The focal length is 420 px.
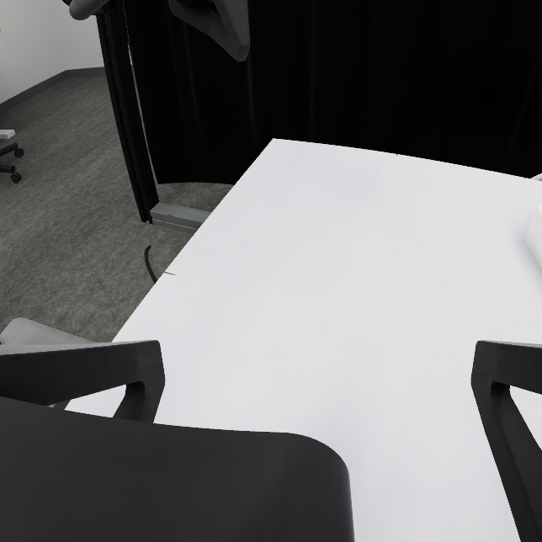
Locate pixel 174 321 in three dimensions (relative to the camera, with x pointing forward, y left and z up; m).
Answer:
(0.241, 0.057, -0.030)

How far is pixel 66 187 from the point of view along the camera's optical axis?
5.702 feet

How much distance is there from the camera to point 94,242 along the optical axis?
1404 millimetres

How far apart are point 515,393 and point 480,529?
75mm

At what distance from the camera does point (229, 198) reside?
1.094ft

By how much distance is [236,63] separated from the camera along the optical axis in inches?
47.10

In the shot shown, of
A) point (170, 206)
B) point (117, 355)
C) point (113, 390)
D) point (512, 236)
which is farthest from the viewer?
point (170, 206)

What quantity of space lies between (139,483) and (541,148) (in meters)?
1.297

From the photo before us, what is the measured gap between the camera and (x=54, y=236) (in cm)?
145.8

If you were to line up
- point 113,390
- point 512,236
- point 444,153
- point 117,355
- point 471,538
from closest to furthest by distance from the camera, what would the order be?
point 117,355 → point 471,538 → point 113,390 → point 512,236 → point 444,153

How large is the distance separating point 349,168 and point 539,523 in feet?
1.068

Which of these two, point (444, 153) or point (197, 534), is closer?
point (197, 534)

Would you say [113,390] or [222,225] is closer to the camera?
[113,390]

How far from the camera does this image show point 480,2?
2.487 ft

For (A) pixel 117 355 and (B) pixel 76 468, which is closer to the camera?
(B) pixel 76 468

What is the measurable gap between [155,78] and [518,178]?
1284 millimetres

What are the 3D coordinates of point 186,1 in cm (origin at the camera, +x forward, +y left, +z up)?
(21.4, 5.6, 16.1)

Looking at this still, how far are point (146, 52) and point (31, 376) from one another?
1.421 m

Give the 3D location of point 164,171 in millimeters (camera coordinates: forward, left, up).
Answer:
(1600, 428, 388)

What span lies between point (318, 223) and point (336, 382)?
133 mm

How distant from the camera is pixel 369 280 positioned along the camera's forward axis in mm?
253

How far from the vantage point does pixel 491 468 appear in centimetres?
15.6

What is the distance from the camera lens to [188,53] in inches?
47.02
